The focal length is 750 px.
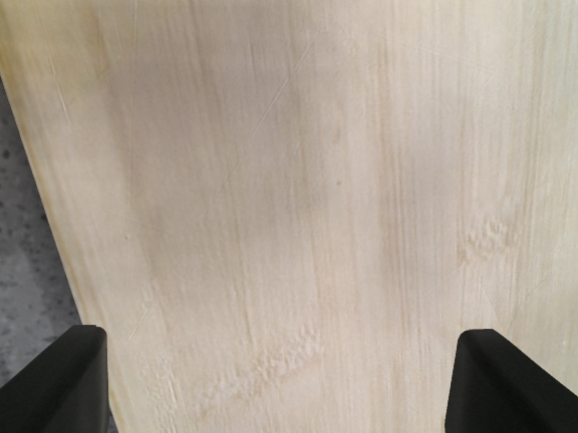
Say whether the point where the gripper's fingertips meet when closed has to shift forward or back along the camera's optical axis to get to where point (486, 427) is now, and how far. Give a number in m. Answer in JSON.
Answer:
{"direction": "back", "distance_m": 0.022}

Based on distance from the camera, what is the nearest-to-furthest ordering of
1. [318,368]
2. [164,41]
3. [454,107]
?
1. [164,41]
2. [454,107]
3. [318,368]

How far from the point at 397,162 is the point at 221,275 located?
0.166ft

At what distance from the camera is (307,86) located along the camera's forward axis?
0.164m

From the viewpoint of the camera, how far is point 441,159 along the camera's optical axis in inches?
7.31

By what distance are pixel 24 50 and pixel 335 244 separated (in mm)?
87

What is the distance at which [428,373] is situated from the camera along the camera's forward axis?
22.2 centimetres

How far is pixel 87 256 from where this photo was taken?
16.6 centimetres

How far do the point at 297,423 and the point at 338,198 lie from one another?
7.2 centimetres

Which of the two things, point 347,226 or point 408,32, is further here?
point 347,226

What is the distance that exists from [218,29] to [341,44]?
2.8 centimetres

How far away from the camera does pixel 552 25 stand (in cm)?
17.8

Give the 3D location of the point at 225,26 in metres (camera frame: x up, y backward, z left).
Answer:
(0.039, -0.151, 0.013)

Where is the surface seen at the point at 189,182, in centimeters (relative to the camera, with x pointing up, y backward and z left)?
(0.7, -16.5, 2.2)

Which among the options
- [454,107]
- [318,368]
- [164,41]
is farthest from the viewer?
[318,368]

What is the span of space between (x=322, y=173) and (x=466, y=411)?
78mm

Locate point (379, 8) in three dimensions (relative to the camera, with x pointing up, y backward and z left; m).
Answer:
(0.044, -0.161, -0.019)

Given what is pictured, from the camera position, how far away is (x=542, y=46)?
7.07 inches

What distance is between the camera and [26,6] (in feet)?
0.448

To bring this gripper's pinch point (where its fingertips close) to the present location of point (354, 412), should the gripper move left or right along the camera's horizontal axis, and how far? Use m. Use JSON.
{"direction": "right", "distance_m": 0.021}

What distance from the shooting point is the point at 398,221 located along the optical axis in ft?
0.625

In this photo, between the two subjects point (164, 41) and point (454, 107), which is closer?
point (164, 41)

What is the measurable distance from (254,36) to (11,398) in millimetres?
91

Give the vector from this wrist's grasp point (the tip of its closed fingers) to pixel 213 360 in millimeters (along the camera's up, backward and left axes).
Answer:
(-12, -69, 18)

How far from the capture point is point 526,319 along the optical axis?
225 millimetres

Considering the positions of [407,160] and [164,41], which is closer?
[164,41]

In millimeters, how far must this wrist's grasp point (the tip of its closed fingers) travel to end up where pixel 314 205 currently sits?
63
